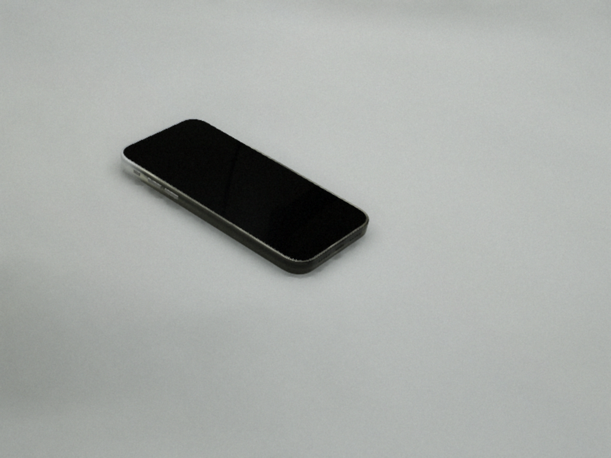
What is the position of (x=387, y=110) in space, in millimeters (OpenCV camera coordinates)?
(59, -85, 737)

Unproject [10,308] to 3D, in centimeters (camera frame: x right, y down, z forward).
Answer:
(-14.7, 4.0, 51.1)

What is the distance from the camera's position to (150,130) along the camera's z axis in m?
0.666

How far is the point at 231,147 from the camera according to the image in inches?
25.35

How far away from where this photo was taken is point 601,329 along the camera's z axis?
0.569 metres

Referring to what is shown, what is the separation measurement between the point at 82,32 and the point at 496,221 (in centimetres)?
34.0

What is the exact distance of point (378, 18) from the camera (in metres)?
0.863

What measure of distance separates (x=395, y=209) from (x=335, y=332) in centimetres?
12.7

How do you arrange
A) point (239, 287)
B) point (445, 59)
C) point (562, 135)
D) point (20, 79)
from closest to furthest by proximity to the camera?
point (239, 287) → point (20, 79) → point (562, 135) → point (445, 59)

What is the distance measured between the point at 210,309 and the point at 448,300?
134mm

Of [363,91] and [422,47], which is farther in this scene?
[422,47]

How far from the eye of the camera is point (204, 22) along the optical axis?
0.807m

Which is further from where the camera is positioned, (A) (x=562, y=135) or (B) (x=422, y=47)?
(B) (x=422, y=47)

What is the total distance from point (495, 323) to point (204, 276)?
0.527 feet

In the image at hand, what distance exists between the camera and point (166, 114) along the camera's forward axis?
2.249 feet

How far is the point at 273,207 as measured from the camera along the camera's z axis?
598mm

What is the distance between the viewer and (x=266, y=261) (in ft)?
1.882

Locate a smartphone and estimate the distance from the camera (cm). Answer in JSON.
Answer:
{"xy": [235, 169], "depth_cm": 62.4}
